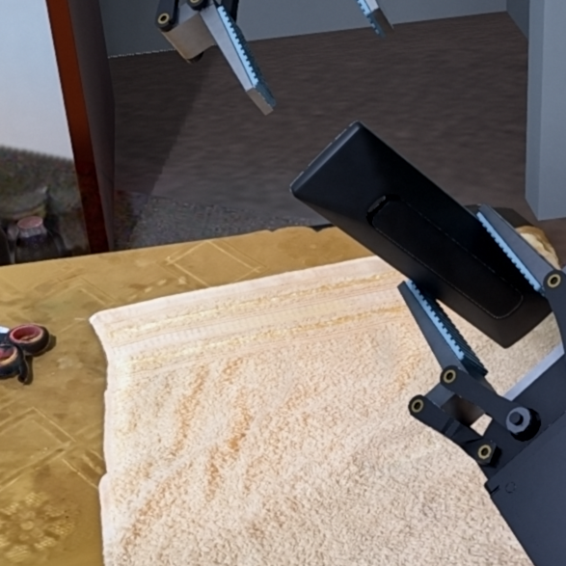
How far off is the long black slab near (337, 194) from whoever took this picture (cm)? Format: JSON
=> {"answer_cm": 57.6}
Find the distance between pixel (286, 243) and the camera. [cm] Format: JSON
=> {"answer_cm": 113.5}
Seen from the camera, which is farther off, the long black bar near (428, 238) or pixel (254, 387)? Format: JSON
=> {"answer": "pixel (254, 387)"}
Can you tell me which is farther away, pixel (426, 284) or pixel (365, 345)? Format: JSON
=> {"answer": "pixel (365, 345)"}
